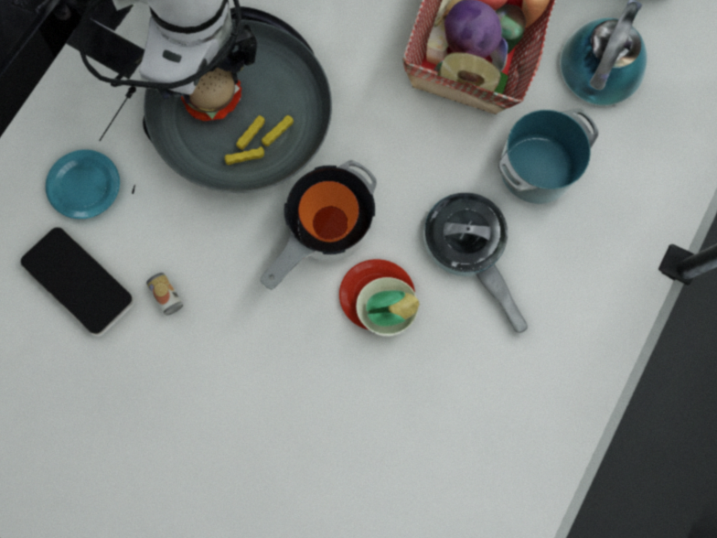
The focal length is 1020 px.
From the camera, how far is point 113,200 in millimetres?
1387

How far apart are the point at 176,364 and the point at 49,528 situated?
0.835 feet

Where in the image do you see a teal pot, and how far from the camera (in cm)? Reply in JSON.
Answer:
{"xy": [565, 142], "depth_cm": 142.6}

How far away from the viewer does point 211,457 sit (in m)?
1.318

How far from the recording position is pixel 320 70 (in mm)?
1389

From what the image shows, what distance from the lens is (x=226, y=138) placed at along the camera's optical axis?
1389 mm

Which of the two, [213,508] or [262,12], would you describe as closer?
[213,508]

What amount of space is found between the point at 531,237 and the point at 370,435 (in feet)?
1.159

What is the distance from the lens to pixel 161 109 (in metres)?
1.390

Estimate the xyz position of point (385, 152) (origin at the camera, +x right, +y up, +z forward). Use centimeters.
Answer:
(3.8, 16.4, 143.3)

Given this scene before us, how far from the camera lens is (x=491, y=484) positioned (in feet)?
4.342

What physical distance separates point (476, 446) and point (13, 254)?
2.180 feet

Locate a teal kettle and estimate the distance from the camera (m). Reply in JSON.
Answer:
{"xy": [599, 81], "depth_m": 1.397}

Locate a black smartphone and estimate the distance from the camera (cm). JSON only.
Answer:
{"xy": [77, 295], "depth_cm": 134.8}

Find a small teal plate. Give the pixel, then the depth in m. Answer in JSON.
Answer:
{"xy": [93, 187], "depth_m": 1.399}

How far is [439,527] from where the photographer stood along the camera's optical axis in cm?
130.7

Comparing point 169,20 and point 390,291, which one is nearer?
point 169,20

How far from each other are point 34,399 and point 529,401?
25.43 inches

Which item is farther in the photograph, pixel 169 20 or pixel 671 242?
pixel 671 242

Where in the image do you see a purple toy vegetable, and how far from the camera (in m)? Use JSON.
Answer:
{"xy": [461, 24], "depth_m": 1.366}

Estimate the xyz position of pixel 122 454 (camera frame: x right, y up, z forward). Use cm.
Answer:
(-30.2, -23.7, 131.4)

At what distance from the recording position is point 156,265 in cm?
137.8
